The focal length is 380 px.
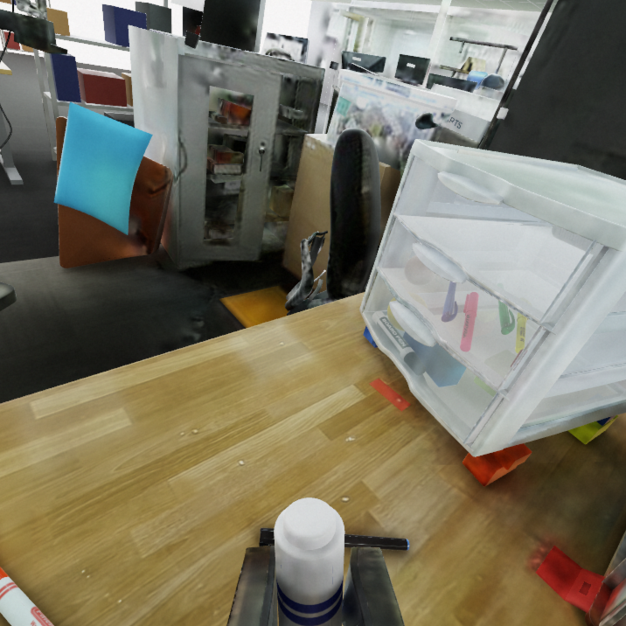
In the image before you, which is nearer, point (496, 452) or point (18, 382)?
point (496, 452)

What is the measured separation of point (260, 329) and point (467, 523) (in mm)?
366

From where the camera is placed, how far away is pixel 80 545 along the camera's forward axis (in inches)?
12.11

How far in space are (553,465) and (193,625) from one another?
0.435m

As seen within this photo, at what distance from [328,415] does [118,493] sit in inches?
9.28

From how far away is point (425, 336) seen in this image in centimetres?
41.9

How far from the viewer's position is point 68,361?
144.2 cm

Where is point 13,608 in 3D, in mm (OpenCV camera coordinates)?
(-203, 201, 257)

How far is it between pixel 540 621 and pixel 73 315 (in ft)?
6.080

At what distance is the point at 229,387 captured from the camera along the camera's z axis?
47.7 centimetres

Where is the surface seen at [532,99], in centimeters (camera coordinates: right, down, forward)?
(67.8, -66.0, 115.7)

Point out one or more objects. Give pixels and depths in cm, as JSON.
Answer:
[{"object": "red block", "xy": [501, 463], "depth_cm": 41.4}]

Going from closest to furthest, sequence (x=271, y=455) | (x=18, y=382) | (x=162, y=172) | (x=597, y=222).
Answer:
(x=597, y=222), (x=271, y=455), (x=18, y=382), (x=162, y=172)

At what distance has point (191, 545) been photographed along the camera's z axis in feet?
1.059

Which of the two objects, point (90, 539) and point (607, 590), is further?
point (607, 590)

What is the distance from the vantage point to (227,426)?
1.407ft

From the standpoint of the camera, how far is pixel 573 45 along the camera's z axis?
1.052 metres

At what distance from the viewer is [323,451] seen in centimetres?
42.5
